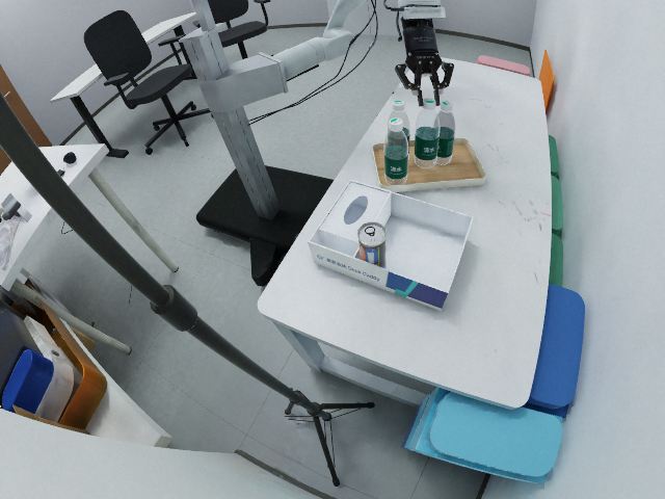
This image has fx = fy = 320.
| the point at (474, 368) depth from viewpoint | 539 mm |
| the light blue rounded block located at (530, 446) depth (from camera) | 460 mm |
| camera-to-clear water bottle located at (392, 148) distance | 718 mm |
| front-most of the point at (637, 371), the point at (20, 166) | The point at (20, 166) |
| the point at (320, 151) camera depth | 1804 mm |
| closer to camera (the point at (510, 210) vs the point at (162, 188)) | The point at (510, 210) |
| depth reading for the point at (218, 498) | 457 mm |
